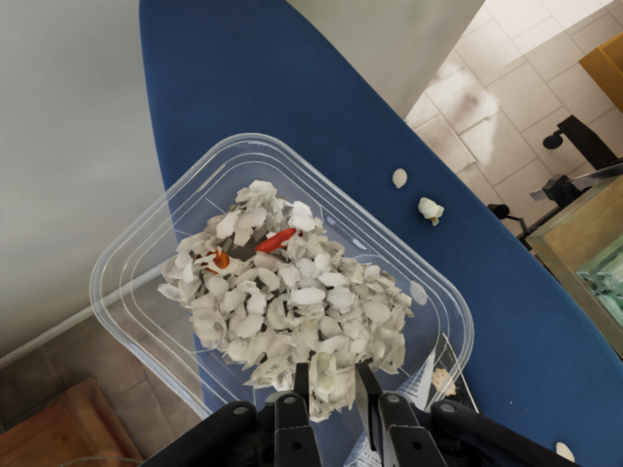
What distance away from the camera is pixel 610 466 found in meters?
0.188

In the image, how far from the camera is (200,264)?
156 millimetres

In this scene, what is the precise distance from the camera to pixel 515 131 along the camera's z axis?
3.996 ft

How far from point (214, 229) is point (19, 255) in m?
0.638

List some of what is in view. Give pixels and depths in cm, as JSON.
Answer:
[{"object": "pumpkin seeds", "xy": [355, 346], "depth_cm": 14.7}, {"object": "red sweet", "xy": [272, 241], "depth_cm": 15.5}, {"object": "popcorn", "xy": [429, 210], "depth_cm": 19.3}]

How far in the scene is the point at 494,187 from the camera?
1172 millimetres

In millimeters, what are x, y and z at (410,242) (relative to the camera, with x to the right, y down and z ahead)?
(87, 7, 203)

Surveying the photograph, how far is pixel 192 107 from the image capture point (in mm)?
206

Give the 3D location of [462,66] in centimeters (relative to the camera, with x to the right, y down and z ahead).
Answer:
(82.8, -91.7, 126.3)

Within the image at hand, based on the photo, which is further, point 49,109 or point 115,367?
point 115,367

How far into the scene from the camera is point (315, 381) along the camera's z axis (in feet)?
0.459

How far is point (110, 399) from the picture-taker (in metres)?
0.995

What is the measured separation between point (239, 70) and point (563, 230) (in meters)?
0.447

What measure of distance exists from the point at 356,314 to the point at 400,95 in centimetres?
94.0

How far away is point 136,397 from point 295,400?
1.342 metres

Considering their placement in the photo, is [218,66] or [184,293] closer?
[184,293]

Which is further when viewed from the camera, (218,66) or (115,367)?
(115,367)

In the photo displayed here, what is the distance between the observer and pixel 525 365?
19.5cm
